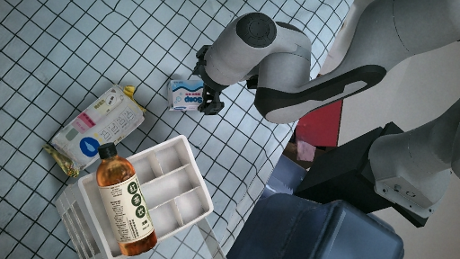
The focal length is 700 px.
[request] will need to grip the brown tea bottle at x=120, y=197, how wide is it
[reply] about 67 mm
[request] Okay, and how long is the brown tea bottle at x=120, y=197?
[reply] about 171 mm
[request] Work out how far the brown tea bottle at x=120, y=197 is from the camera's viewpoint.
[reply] about 1145 mm
